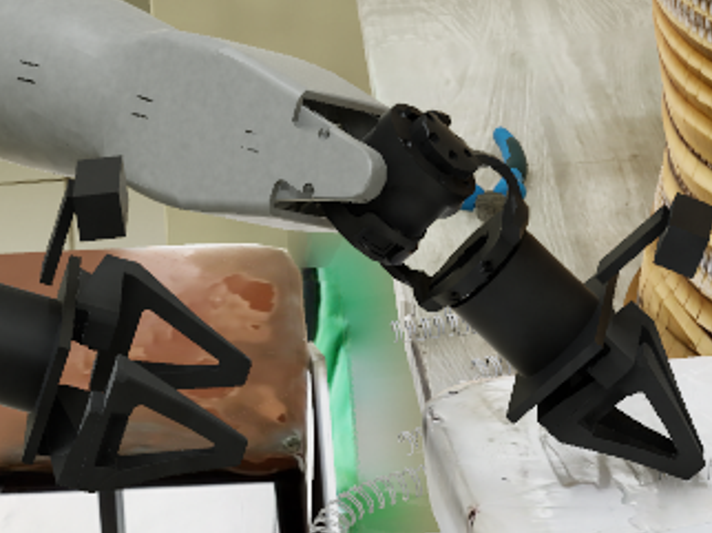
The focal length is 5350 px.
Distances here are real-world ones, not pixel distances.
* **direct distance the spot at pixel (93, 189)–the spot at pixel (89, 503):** 85 cm.
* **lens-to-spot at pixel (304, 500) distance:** 337 cm.
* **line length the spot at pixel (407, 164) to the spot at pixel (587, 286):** 15 cm.
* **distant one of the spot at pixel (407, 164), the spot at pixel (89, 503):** The spot at pixel (89, 503).
